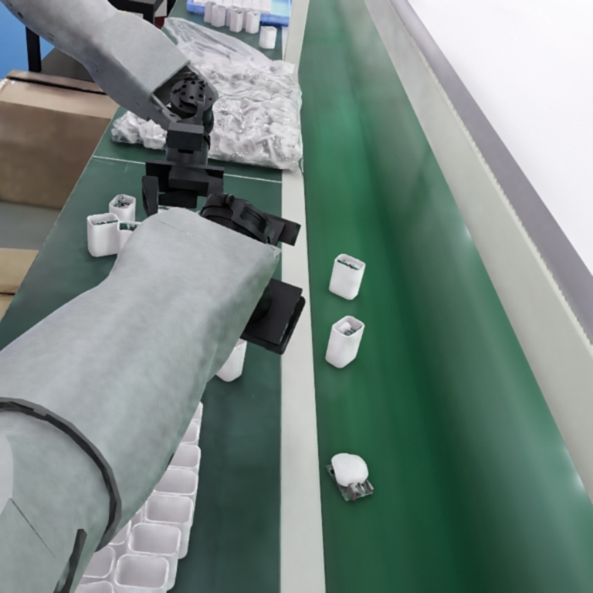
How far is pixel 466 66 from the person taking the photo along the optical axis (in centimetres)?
49.8

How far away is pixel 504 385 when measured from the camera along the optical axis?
936mm

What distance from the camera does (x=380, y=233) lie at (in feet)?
4.022

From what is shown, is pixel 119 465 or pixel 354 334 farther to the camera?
pixel 354 334

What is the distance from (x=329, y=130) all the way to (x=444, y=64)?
109.5 cm

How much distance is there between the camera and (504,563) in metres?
0.705

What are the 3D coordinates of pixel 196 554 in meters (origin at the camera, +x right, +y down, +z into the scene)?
(-0.094, 0.241, 0.652)

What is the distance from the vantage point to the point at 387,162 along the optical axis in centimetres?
148.8

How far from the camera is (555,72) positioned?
0.522 m

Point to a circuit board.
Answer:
(350, 465)

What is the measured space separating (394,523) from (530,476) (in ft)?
0.631

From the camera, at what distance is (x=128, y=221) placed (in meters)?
1.011

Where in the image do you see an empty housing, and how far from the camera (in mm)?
[150,542], 620 mm

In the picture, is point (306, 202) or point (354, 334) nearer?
point (354, 334)

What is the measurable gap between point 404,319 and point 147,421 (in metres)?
0.731

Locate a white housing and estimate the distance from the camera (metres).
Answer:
(99, 242), 1.005 metres

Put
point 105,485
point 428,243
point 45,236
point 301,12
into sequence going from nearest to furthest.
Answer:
point 105,485, point 428,243, point 301,12, point 45,236

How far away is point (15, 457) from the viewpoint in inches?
10.16

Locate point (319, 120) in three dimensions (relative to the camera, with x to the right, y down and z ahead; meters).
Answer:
(0.053, -0.410, 1.622)

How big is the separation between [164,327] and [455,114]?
24.4cm
